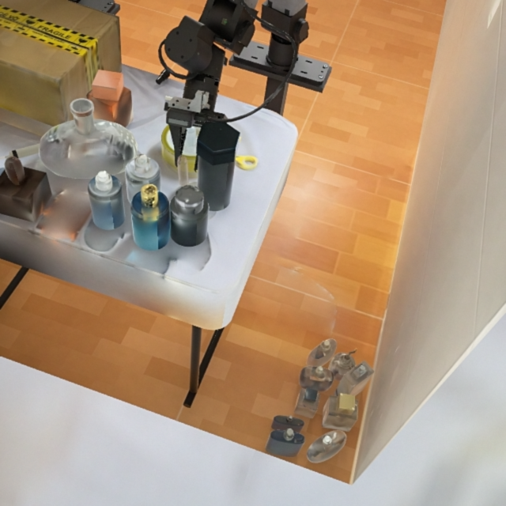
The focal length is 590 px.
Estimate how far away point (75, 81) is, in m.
1.048
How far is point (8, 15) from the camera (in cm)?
108.4
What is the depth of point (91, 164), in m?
0.998
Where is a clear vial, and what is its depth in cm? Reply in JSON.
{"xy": [183, 162], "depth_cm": 97.8}
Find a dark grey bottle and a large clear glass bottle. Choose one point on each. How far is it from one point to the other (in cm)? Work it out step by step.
Dark grey bottle: at (212, 190), depth ≈ 97.1 cm
Large clear glass bottle: at (96, 141), depth ≈ 97.2 cm
Offset across the image ≈ 20.9 cm
Depth offset = 97.2 − 97.1 = 0.1 cm
Straight-line distance = √(offset across the image² + depth offset²) = √(20.9² + 0.1²) = 20.9 cm
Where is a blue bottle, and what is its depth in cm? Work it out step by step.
Location: (156, 223)
Opposite edges: (132, 221), (169, 220)
Size in the image = √((169 − 132)² + (221 − 220)²) = 37 px
True size ≈ 5.8 cm
Depth = focal length × true size ÷ size in the image = 590 × 5.8 ÷ 37 = 92.5 cm
